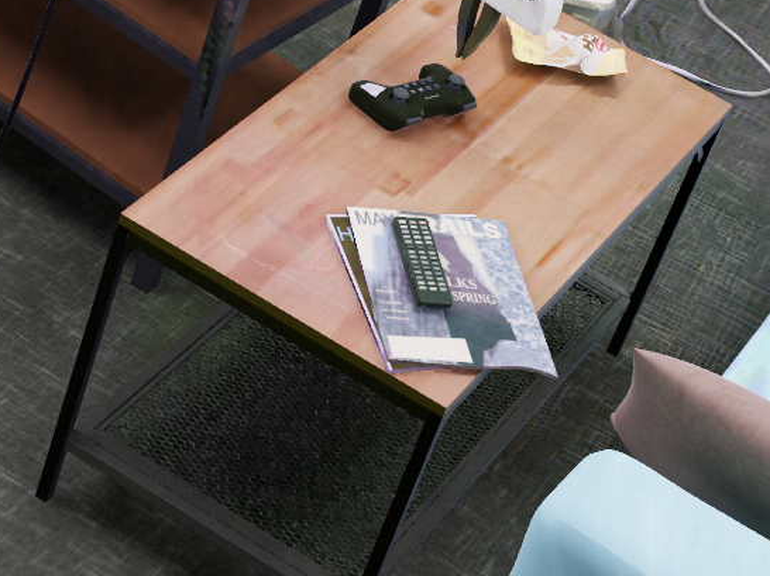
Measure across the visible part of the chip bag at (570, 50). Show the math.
Real size ≈ 16.4 cm
Opposite edges: (512, 39), (626, 61)
Size in the image = √((626 − 512)² + (61 − 39)²) = 116 px
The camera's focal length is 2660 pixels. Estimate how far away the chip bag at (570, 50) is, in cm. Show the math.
Distance from the camera = focal length × real size ÷ size in the image = 2660 × 16.4 ÷ 116 = 376.1 cm
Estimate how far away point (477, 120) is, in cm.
348.7
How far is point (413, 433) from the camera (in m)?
3.51
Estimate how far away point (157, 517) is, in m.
3.40
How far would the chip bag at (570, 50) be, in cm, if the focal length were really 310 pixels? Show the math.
Distance from the camera = focal length × real size ÷ size in the image = 310 × 16.4 ÷ 116 = 43.8 cm
